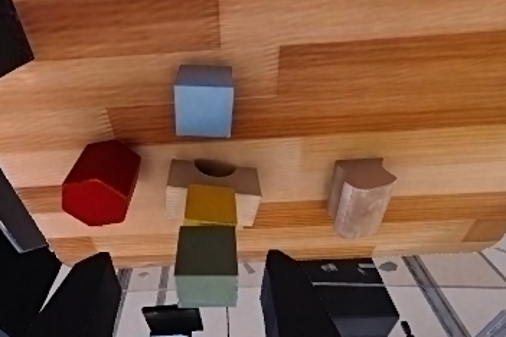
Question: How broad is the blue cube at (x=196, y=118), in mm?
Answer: 29 millimetres

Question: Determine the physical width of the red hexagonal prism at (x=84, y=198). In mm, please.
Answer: 40 millimetres

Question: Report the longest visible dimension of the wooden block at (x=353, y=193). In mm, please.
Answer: 58 millimetres

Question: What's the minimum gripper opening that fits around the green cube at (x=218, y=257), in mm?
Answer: 29 millimetres

